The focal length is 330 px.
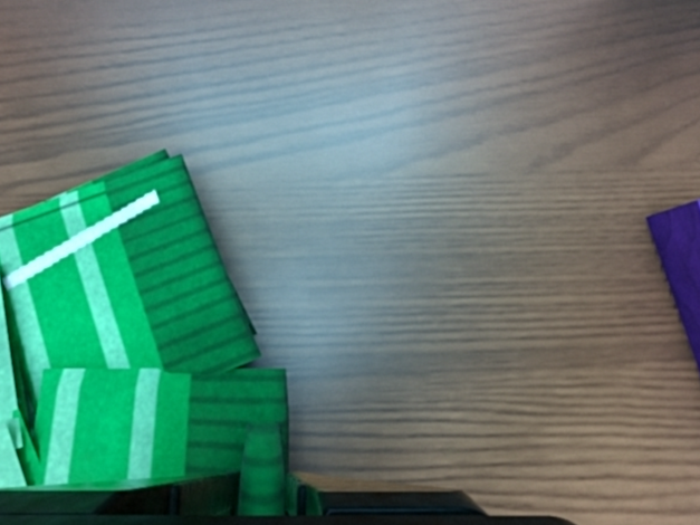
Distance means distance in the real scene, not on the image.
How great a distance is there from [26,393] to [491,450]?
0.18 metres

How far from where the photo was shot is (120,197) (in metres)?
0.12

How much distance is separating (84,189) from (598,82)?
0.797 feet

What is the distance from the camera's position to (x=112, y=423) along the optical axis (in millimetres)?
94

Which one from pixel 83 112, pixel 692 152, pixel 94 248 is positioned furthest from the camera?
pixel 692 152

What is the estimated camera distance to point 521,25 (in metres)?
0.20

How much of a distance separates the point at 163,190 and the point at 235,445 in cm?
9.6

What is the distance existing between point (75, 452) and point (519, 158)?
216 mm

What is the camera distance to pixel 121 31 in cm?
15.3

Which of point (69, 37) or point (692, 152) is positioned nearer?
point (69, 37)

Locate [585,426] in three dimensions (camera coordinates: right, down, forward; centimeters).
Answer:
(9.2, 6.9, 15.5)

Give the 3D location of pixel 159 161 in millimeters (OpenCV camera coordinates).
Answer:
(-81, -41, 125)

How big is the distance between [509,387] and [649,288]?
0.08m

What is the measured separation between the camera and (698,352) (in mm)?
169

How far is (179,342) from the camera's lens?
0.11 m

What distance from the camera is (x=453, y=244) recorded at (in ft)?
0.53

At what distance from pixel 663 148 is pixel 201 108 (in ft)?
0.72

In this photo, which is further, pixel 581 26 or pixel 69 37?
pixel 581 26

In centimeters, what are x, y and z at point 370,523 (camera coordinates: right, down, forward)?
(0.1, 2.5, 3.2)

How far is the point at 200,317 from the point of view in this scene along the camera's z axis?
110 millimetres

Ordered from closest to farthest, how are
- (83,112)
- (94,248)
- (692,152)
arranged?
(94,248) < (83,112) < (692,152)

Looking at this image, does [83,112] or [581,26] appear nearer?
[83,112]

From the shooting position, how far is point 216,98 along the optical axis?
0.508 ft
